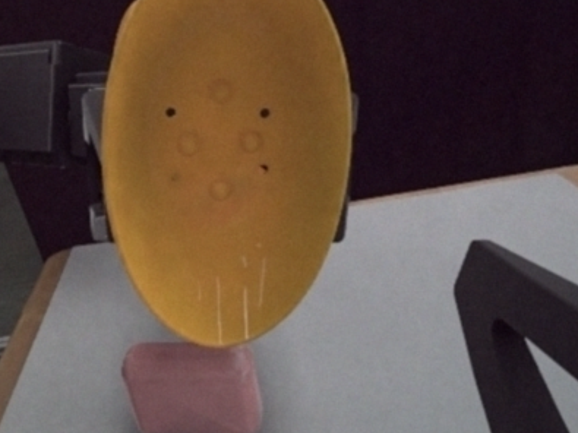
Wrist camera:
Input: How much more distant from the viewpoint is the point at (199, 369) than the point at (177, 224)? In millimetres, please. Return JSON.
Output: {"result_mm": 95}
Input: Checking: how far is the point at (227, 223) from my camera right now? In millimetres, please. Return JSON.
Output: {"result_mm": 199}
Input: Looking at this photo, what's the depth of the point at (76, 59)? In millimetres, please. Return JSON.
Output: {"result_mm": 426}
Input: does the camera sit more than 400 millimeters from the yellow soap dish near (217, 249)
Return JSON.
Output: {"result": false}
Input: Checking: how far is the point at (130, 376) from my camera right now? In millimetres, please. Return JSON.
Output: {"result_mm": 294}
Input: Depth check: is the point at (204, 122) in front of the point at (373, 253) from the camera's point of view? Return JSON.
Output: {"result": true}
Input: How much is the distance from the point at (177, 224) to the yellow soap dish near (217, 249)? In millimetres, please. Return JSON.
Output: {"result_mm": 19}
